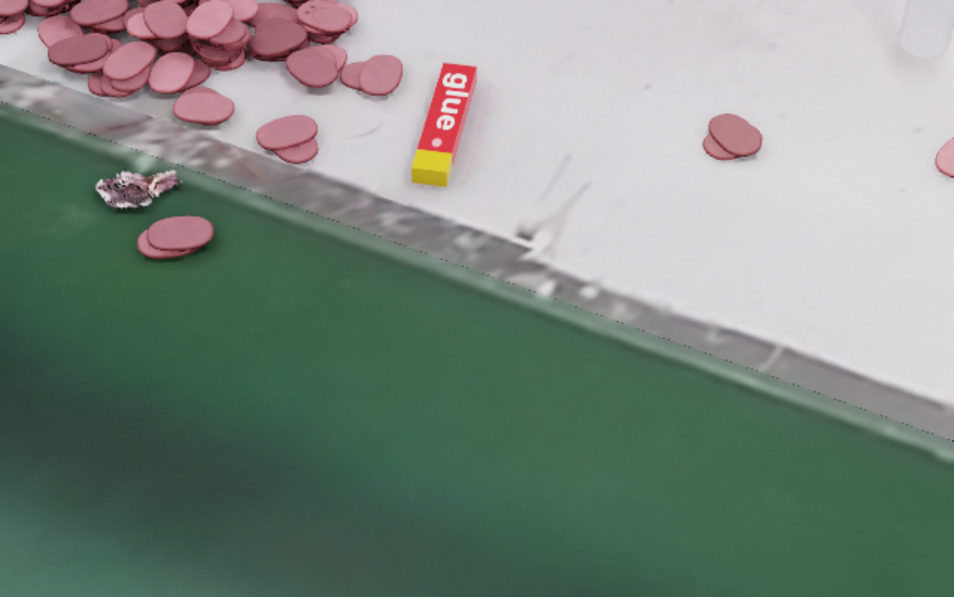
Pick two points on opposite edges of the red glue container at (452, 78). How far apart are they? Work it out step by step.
Real span ≈ 2.2 cm
Edges: (426, 119), (463, 129)
Apparent span = sqrt((463 - 426)^2 + (129 - 119)^2) = 38 px
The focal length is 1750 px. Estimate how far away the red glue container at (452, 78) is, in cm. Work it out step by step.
Depth = focal length * real span / apparent span = 1750 * 2.2 / 38 = 101.3 cm
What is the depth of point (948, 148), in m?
0.976
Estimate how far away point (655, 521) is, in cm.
81.5
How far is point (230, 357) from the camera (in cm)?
88.3
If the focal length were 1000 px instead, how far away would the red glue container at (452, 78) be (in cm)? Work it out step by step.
Depth = focal length * real span / apparent span = 1000 * 2.2 / 38 = 57.9 cm
